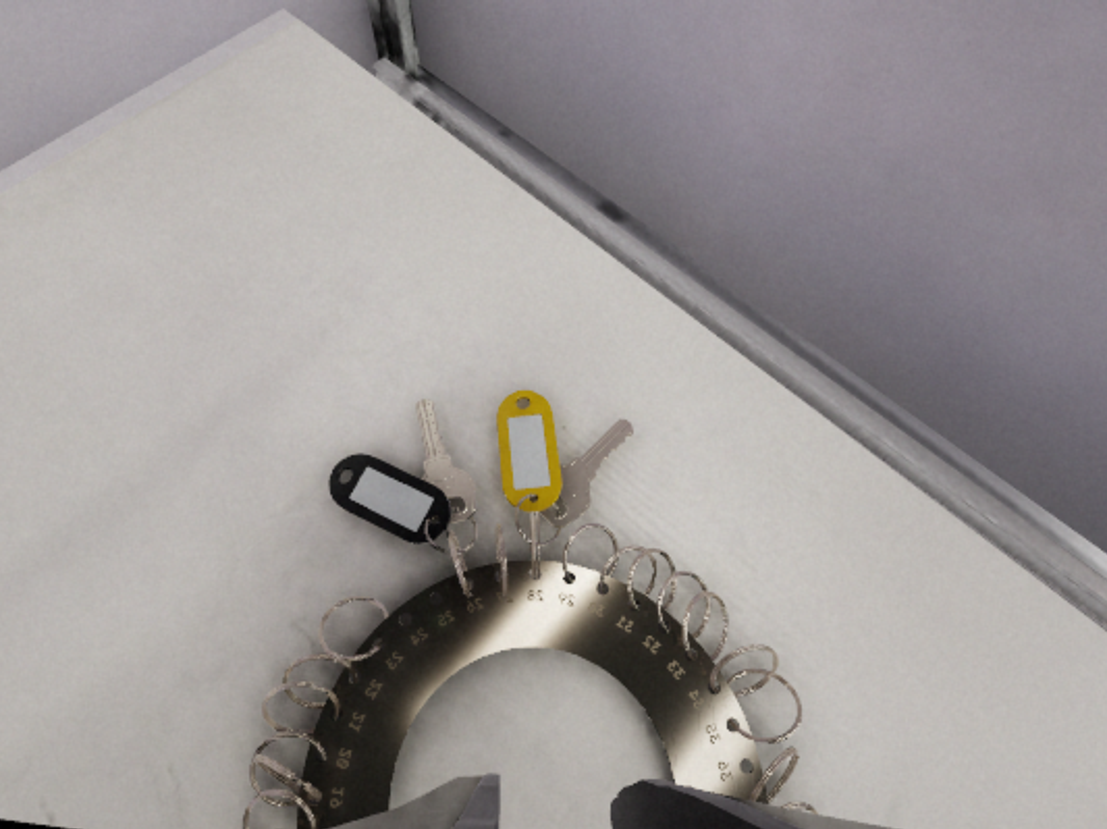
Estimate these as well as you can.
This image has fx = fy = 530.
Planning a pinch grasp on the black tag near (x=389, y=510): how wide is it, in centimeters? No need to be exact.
Approx. 2cm
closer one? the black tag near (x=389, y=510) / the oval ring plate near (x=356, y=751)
The oval ring plate
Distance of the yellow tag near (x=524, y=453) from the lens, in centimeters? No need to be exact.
Approx. 20cm
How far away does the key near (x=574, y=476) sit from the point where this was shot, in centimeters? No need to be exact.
Approx. 20cm
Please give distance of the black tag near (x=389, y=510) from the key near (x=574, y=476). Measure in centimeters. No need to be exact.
Approx. 7cm
